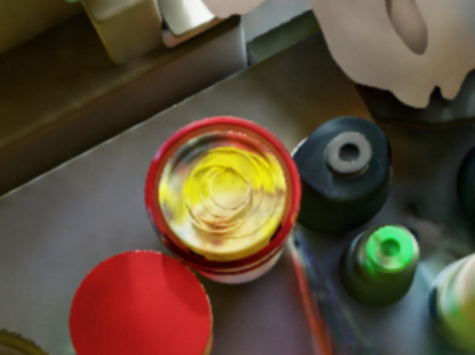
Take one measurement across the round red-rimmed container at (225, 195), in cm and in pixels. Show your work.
Physical size: about 5.8 cm
Opposite edges: (167, 163), (278, 225)
Size in the image = sqrt((278 - 167)^2 + (225 - 163)^2) = 127 px
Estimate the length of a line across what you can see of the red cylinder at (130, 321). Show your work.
Physical size: about 6.6 cm
Opposite edges: (68, 321), (212, 321)
Size in the image = 212 - 68 = 144 px
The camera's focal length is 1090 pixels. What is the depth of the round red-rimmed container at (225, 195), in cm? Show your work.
Distance = focal length * physical size / size in the image = 1090 * 5.8 / 127 = 49.8 cm
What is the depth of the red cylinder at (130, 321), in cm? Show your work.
Distance = focal length * physical size / size in the image = 1090 * 6.6 / 144 = 50.0 cm
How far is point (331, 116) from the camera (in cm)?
63.4
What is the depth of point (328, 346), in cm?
60.5
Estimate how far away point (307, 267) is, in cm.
61.6
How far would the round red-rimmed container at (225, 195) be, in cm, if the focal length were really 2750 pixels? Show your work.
Distance = focal length * physical size / size in the image = 2750 * 5.8 / 127 = 125.6 cm
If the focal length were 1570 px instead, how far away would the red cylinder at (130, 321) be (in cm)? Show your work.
Distance = focal length * physical size / size in the image = 1570 * 6.6 / 144 = 72.0 cm
